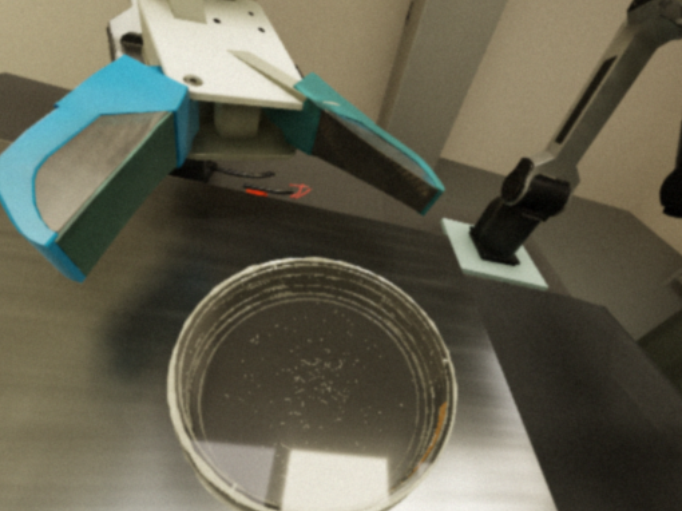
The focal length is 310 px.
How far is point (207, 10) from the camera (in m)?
0.170
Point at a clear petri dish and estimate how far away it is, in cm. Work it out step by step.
Location: (278, 401)
Edge pixels: (209, 294), (409, 494)
Size in pixels = √((409 - 209)² + (494 - 294)²) = 283 px
Actual size ≈ 9.4 cm
Depth = focal length × actual size / size in pixels = 310 × 9.4 / 283 = 10.3 cm
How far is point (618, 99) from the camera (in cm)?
43.4
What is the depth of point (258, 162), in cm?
57.8
